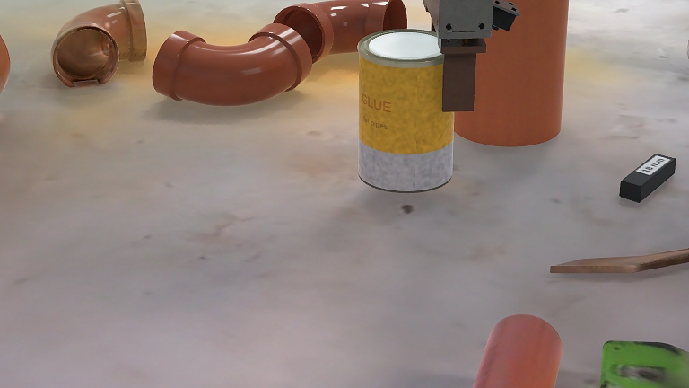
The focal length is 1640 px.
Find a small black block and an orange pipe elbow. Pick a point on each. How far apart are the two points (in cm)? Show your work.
Small black block: at (636, 191), depth ≈ 145.8 cm
Orange pipe elbow: at (263, 73), depth ≈ 163.6 cm
Difference across the image ≈ 36.1 cm
Depth difference = 163.6 - 145.8 = 17.8 cm
Straight-line distance = sqrt(difference across the image^2 + depth difference^2) = sqrt(36.1^2 + 17.8^2) = 40.2 cm
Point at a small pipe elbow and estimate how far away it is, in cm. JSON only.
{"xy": [93, 53], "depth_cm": 178.3}
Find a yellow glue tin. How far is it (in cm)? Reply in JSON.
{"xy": [409, 119], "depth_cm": 139.5}
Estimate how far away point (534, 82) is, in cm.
154.9
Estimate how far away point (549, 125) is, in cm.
158.0
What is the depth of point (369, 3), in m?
1.770
